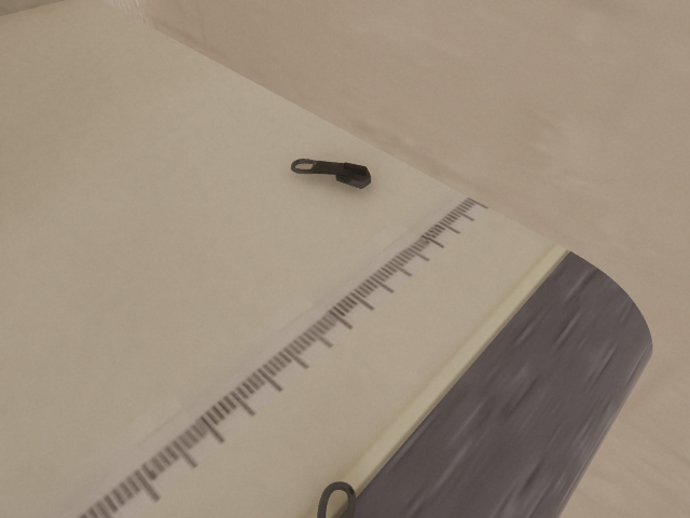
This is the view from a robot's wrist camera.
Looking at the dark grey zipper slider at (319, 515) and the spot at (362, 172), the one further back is the spot at (362, 172).
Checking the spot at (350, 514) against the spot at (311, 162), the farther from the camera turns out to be the spot at (311, 162).
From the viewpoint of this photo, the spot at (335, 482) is 11.6 cm away.
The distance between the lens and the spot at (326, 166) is 20.0 cm.
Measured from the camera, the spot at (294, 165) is 20.5 cm away.
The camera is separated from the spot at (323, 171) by 19.8 cm.
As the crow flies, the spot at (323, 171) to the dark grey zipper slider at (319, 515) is 13.0 cm.
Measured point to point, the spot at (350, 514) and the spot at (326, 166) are 13.3 cm apart.
